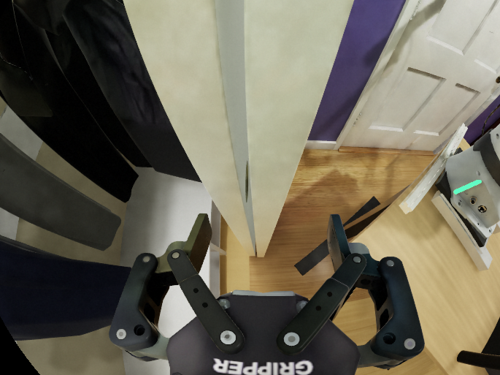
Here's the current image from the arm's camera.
To center the point at (x=106, y=1) on the tool axis, the gripper moves 228 mm to the left and 229 mm up.
The sideways and vertical offset from the gripper's axis to the point at (x=93, y=31) is 269 mm to the left and 196 mm up.
The image puts the point at (x=93, y=31) at a depth of 193 mm.
The forward distance from the fingertips along the tool axis to the point at (x=106, y=1) is 124 mm.
